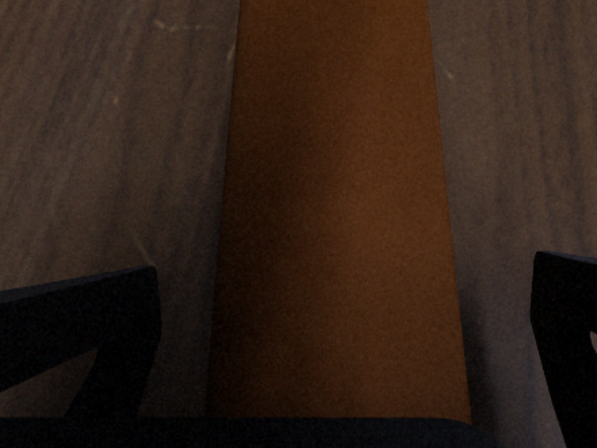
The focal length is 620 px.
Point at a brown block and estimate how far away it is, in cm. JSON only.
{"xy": [355, 48], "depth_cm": 12.1}
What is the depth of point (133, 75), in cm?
18.4
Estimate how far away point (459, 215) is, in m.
0.16
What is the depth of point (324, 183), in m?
0.11
